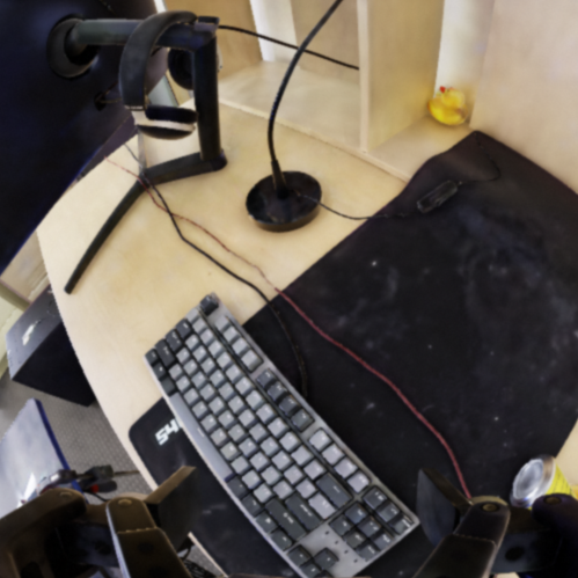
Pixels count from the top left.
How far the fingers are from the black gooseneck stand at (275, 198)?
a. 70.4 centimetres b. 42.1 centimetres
b.
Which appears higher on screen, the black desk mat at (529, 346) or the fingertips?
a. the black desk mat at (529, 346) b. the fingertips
a.
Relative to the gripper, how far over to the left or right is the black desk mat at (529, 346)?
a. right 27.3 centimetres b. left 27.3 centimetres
a.
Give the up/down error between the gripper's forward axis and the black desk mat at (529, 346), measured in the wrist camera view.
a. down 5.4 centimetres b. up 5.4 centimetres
b.
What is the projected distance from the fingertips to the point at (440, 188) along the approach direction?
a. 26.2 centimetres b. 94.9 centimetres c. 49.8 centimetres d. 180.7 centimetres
a.
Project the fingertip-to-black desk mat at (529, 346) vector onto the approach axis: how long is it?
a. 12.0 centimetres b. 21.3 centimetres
b.
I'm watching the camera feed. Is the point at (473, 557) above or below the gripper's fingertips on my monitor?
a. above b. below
b.
